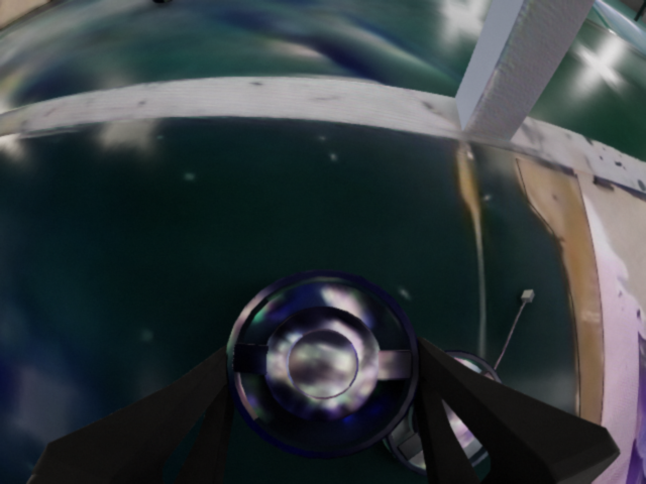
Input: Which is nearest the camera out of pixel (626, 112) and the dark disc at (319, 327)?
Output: The dark disc at (319, 327).
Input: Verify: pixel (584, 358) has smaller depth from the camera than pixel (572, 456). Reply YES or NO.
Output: NO.
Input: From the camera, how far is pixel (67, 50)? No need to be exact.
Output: Roughly 30cm.
